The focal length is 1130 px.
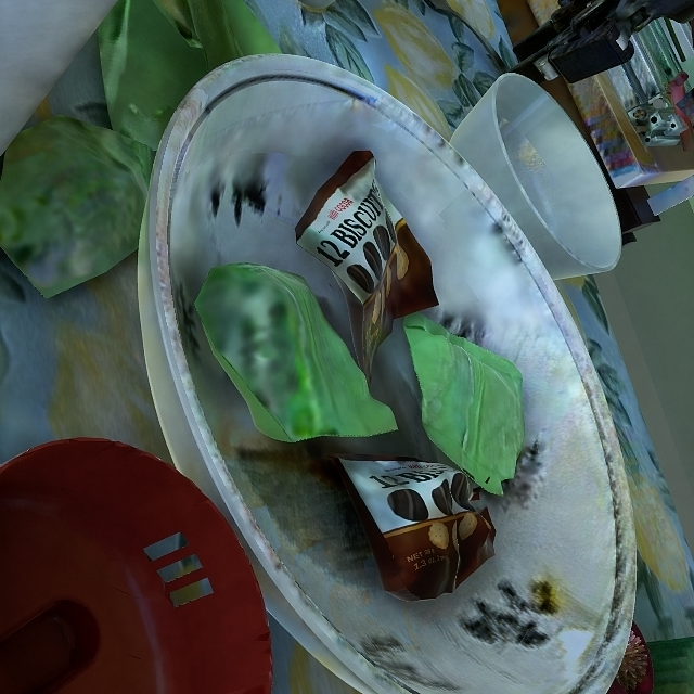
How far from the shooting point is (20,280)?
44.7 cm

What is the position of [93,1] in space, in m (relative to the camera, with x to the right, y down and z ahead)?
(-0.062, -0.085, 0.279)

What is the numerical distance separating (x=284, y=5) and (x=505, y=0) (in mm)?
506

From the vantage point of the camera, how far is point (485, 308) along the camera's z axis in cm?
64.7

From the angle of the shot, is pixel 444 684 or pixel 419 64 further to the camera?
pixel 419 64

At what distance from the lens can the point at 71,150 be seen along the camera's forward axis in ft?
1.557

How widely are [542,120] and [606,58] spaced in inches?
2.70

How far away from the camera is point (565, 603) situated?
567 millimetres

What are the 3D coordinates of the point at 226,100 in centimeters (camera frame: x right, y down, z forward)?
(-5.2, -10.6, 48.8)

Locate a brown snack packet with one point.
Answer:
[408,547]

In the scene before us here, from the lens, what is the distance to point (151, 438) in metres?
0.466

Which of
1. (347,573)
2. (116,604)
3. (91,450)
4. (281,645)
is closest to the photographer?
(91,450)

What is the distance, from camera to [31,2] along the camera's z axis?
0.271 meters

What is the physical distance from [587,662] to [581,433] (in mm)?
146

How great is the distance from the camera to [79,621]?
1.281 feet

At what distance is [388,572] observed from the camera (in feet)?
1.644

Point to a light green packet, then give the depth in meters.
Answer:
(486, 433), 0.589 meters

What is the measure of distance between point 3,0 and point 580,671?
15.31 inches

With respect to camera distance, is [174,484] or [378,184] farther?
[378,184]
